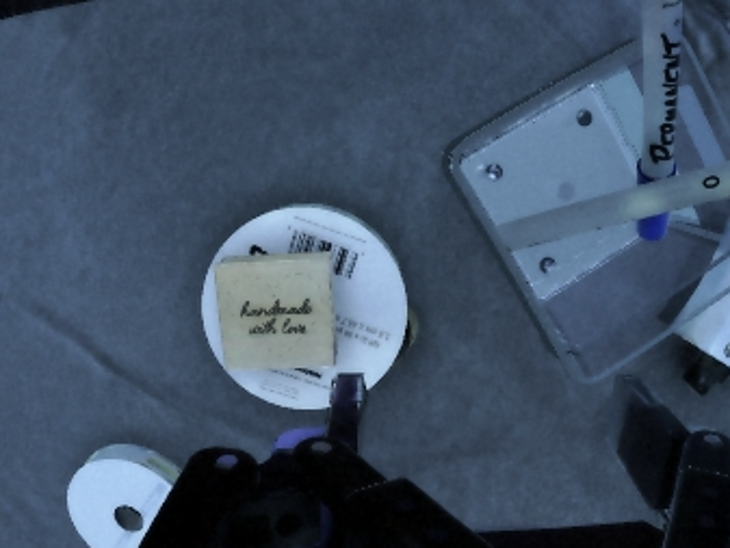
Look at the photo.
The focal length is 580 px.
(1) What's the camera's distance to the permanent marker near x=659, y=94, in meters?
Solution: It's 0.180 meters away.
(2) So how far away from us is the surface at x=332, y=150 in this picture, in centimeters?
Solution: The surface at x=332, y=150 sits about 28.2 centimeters away.
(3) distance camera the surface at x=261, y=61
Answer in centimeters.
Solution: Somewhere near 27.3 centimeters.
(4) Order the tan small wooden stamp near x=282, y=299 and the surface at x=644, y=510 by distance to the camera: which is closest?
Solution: The tan small wooden stamp near x=282, y=299, it seems.
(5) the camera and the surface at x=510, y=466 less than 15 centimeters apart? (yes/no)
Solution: no
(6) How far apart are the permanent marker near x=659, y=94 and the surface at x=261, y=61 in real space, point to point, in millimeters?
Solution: ~184 millimeters
